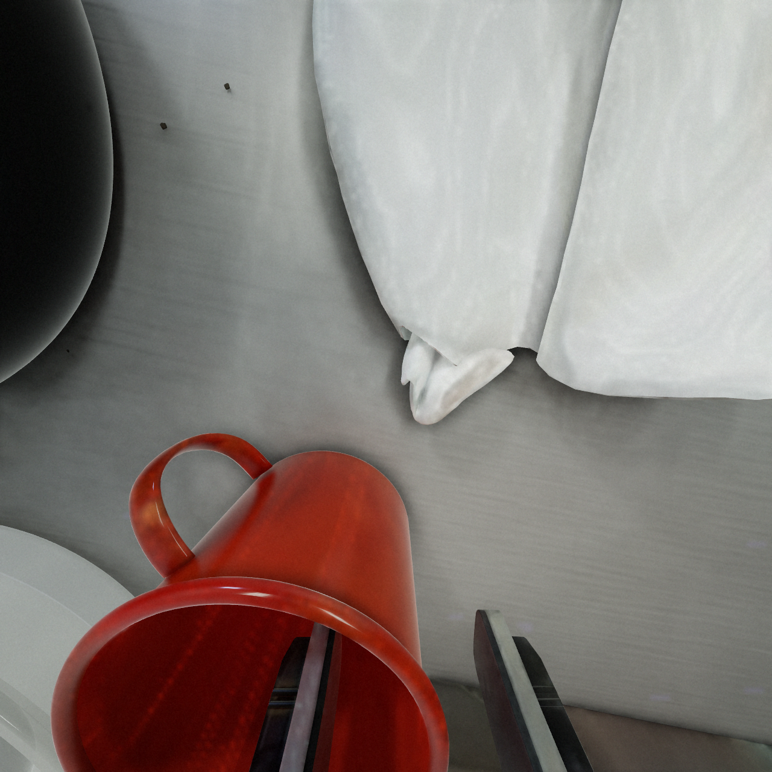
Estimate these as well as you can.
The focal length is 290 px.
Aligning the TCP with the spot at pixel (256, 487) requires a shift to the left.
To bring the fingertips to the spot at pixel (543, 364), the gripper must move two inches to the right, three inches up and one inch forward.
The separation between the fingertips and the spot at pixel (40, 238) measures six inches.
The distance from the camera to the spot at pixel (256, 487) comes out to four inches.
